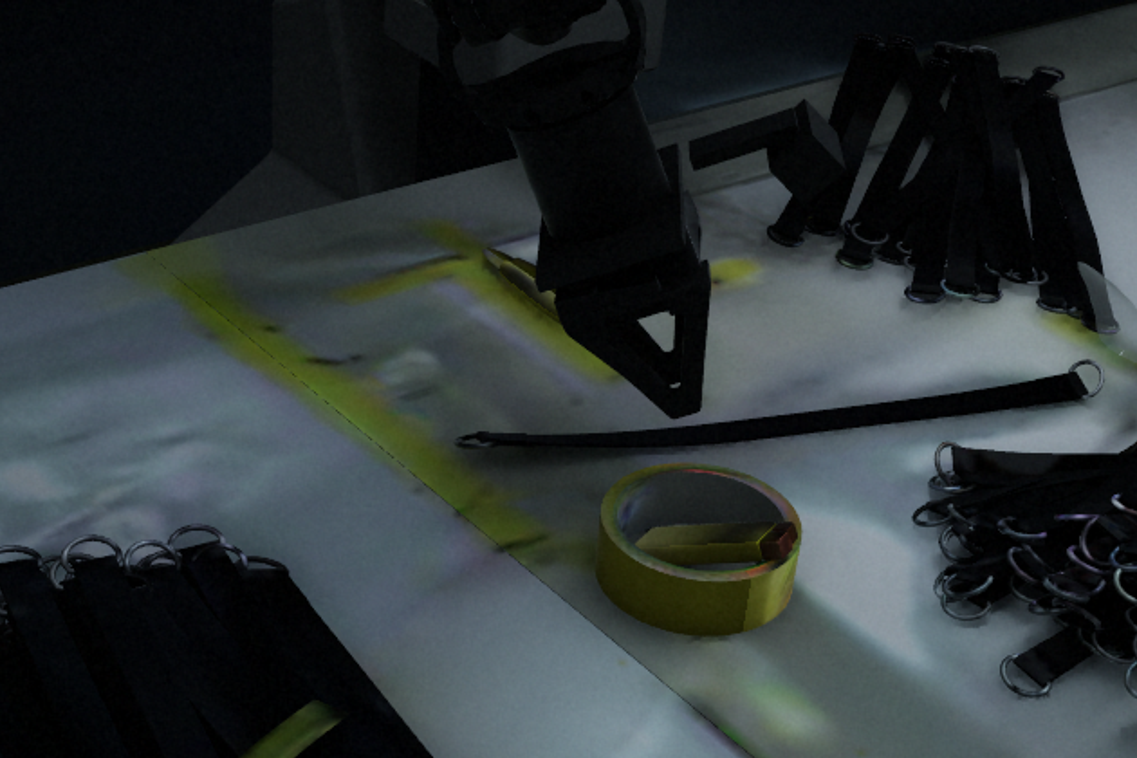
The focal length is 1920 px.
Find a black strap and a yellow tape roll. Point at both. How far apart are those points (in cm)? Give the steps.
Black strap: at (850, 145), depth ≈ 129.5 cm
Yellow tape roll: at (724, 489), depth ≈ 89.9 cm
Gap across the image ≈ 24.1 cm
Depth gap = 129.5 - 89.9 = 39.6 cm
Total distance = √(gap across the image² + depth gap²) = √(24.1² + 39.6²) = 46.4 cm
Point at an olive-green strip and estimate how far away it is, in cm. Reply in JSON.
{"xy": [280, 739], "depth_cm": 69.7}
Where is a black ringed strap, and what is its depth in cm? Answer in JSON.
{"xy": [1054, 383], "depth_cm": 105.1}
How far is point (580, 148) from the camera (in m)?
0.798
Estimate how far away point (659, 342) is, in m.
1.056
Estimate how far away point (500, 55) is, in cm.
141.0
